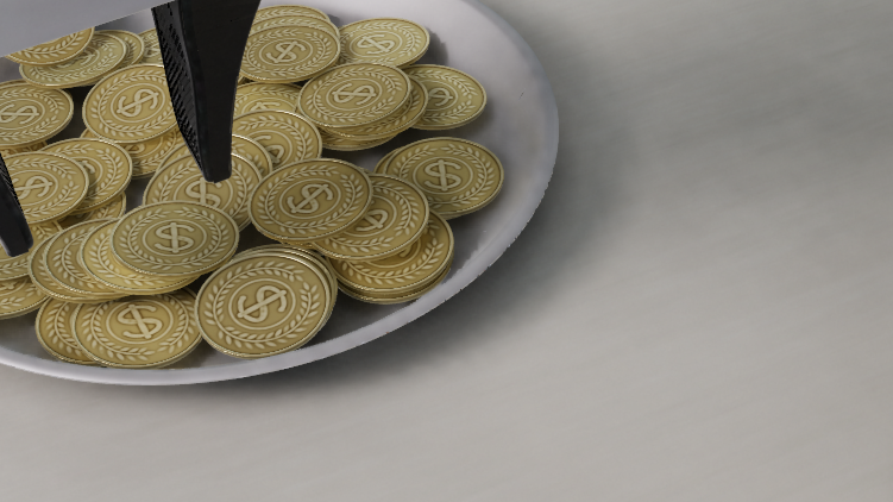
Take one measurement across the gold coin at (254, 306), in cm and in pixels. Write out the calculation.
Real span ≈ 3.4 cm
Edge pixels: (195, 320), (329, 290)
Span in the image = √((329 - 195)² + (320 - 290)²) = 137 px
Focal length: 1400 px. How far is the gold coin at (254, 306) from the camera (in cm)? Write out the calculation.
Distance = focal length · real span / span in the image = 1400 · 3.4 / 137 = 34.7 cm
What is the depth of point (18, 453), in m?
0.334
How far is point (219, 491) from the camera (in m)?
0.322
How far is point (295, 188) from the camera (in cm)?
38.1
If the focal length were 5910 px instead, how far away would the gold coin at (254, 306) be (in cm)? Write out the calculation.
Distance = focal length · real span / span in the image = 5910 · 3.4 / 137 = 146.7 cm
